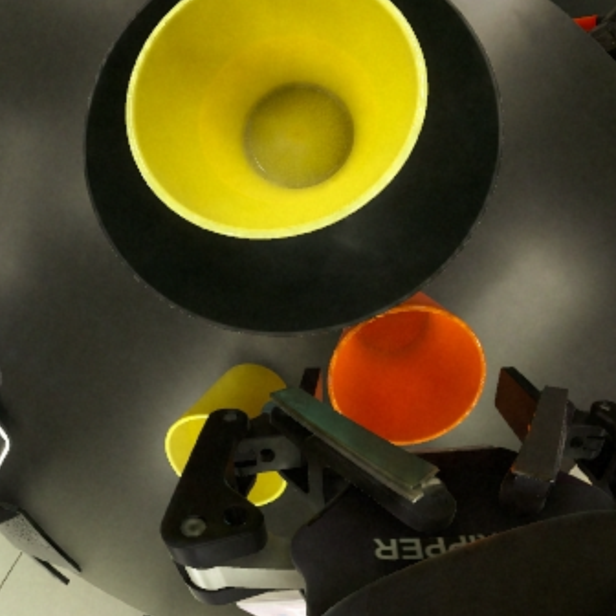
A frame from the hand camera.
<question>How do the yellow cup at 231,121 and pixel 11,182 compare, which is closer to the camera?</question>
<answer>The yellow cup at 231,121</answer>
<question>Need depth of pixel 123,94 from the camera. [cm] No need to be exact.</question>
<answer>About 12 cm</answer>
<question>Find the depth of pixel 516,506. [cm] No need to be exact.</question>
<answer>About 6 cm</answer>
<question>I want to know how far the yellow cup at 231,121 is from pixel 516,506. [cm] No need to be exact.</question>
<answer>About 17 cm</answer>
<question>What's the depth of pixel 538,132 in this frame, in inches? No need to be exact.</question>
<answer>About 7 in</answer>
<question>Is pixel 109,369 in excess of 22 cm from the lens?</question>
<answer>Yep</answer>
